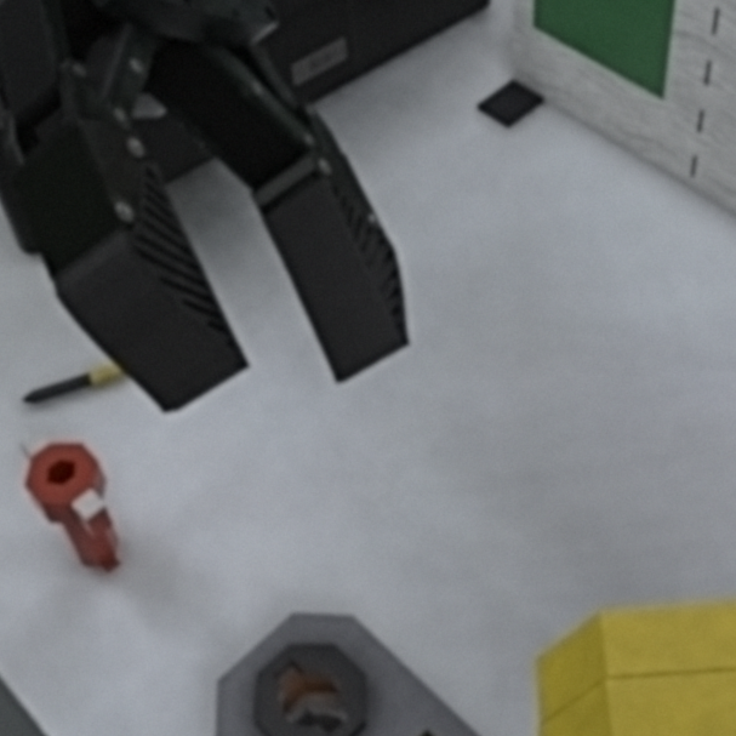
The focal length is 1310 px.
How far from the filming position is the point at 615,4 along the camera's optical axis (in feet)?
2.16

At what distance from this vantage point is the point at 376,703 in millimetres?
507

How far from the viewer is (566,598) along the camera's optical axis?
22.67 inches

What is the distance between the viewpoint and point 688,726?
0.997 feet

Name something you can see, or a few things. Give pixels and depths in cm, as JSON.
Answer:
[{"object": "cover", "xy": [719, 642], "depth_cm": 32.0}]

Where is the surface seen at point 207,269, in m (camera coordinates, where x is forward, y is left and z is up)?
(0.702, 0.086, 0.053)

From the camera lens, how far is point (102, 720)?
1.829 feet

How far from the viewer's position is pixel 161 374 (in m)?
0.33

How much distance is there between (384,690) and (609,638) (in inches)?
7.84

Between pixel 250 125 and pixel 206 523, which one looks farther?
pixel 206 523

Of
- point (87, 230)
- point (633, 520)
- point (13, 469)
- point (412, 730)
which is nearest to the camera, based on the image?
point (87, 230)

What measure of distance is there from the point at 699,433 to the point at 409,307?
15.4 centimetres

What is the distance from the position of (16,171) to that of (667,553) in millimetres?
359

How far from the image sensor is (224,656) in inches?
22.47

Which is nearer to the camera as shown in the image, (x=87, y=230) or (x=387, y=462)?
(x=87, y=230)

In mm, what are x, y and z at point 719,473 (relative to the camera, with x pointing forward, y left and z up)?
(606, -156, -46)

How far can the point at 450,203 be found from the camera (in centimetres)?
71.7

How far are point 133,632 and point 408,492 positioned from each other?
138 mm
